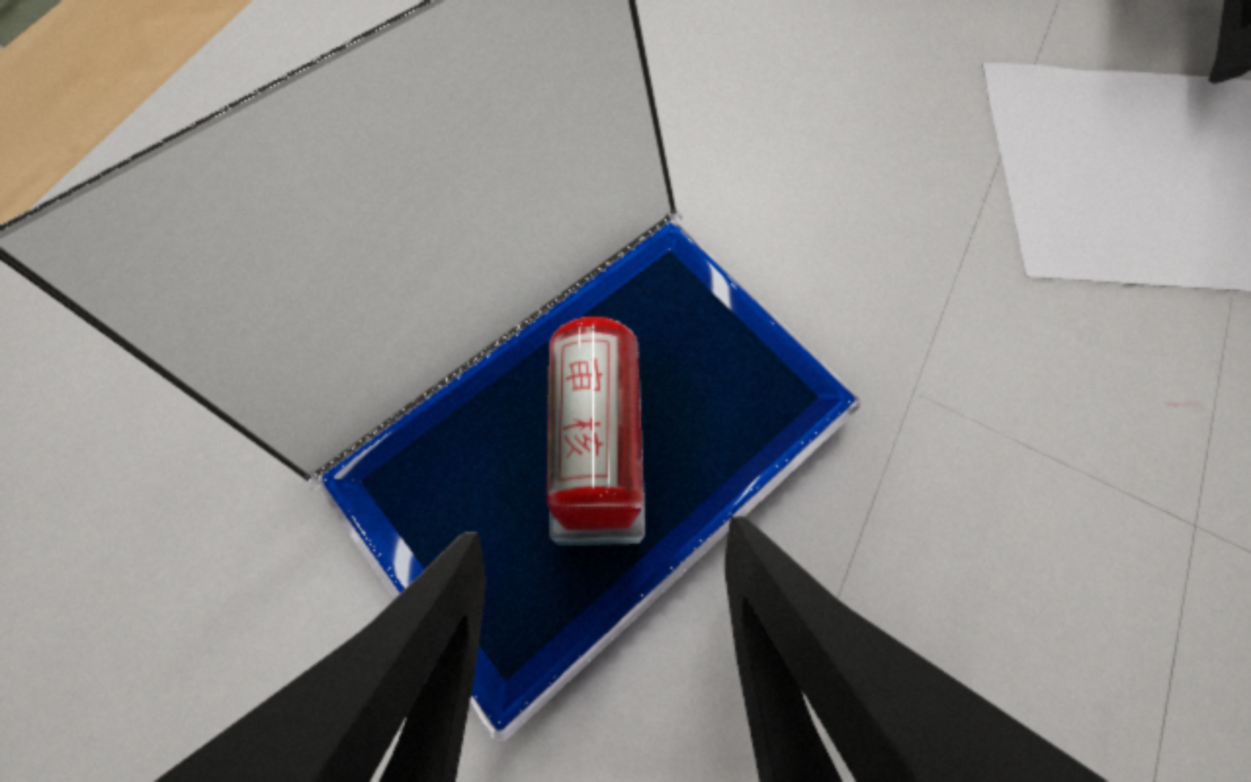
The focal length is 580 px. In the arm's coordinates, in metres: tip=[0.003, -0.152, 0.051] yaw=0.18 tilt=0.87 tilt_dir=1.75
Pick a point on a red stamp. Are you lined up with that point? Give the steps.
Red stamp: pixel (595, 347)
Where the gripper would land if lowered straight down: (605, 561)
Gap right in the picture ≈ -0.002 m
Gap up in the picture ≈ 0.039 m
Picture right, in the arm's axes = (cos(yaw), sin(yaw)) = (cos(0.18), sin(0.18)) = (0.984, 0.179)
Picture up, in the arm's axes = (-sin(yaw), cos(yaw)) = (-0.179, 0.984)
Move = gap right × picture right + gap up × picture up = -0.002 × (0.984, 0.179) + 0.039 × (-0.179, 0.984) = (-0.009, 0.038) m
Target = tip + move = (0.003, -0.152) + (-0.009, 0.038) = (-0.006, -0.114) m
Length of the move = √((-0.009)² + 0.038²) = 0.039 m
Lined up (within 0.02 m)? 0.039 ≥ 0.02, so no
